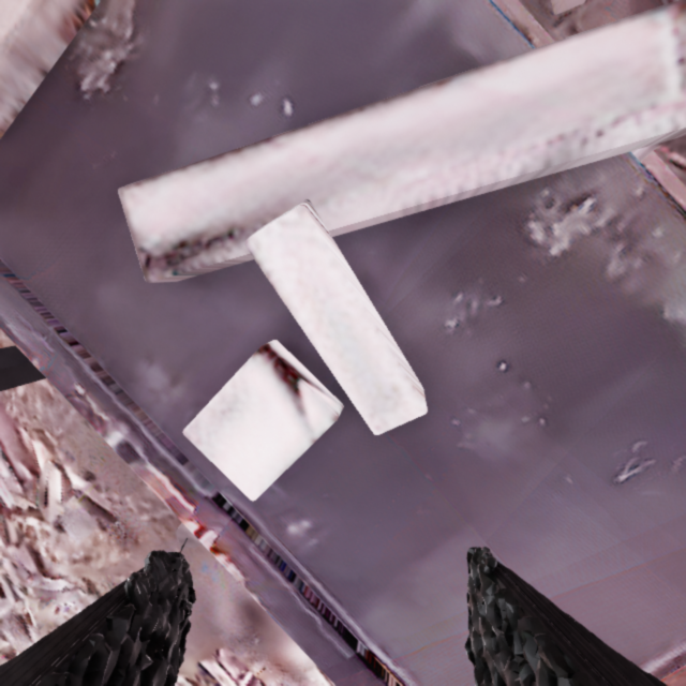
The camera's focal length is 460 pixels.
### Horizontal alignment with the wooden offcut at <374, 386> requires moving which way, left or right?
right

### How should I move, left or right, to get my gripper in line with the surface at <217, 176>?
left

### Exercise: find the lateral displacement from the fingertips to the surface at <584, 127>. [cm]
right: 10.4 centimetres

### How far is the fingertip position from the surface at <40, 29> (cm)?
~28.8 centimetres

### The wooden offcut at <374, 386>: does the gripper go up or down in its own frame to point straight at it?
down

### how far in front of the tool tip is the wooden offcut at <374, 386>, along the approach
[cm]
~13.2 centimetres

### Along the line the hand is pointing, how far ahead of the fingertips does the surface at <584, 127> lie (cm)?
~13.8 centimetres

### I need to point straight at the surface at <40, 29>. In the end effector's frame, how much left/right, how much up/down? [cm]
left: 14.7 centimetres; up: 15.0 centimetres

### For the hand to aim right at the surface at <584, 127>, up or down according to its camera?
up

